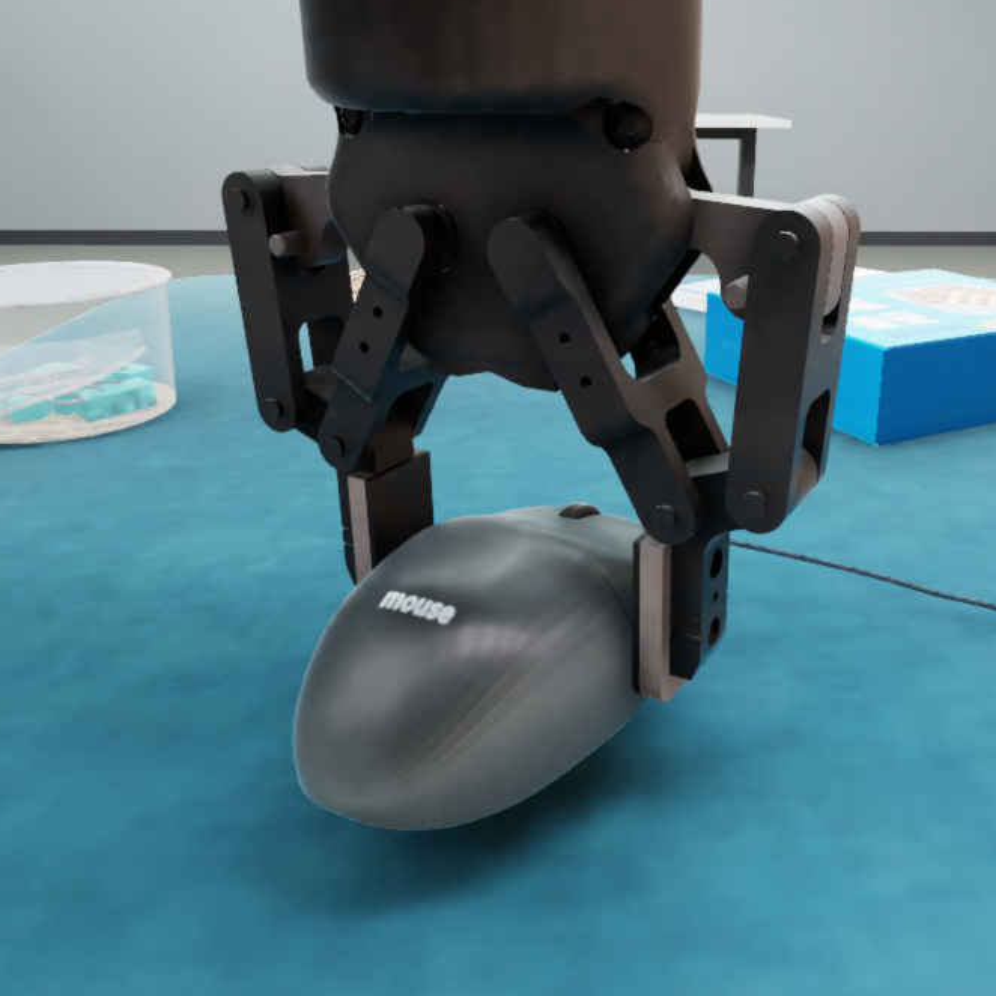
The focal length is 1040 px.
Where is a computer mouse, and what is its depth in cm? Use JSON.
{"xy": [428, 680], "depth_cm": 19.5}
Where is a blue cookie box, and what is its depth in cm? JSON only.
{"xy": [900, 342], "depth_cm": 45.6}
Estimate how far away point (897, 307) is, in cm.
52.5
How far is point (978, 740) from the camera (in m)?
0.257
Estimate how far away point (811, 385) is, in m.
0.186
